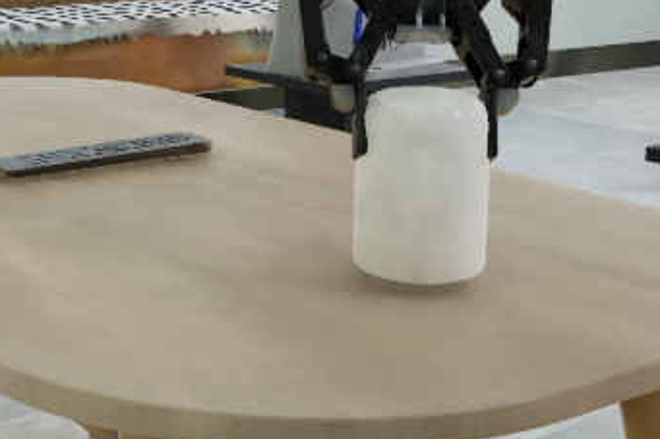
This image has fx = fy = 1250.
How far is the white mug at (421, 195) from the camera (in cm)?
66.6
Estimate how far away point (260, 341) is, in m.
0.587
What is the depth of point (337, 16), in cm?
143.8
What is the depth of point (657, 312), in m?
0.628
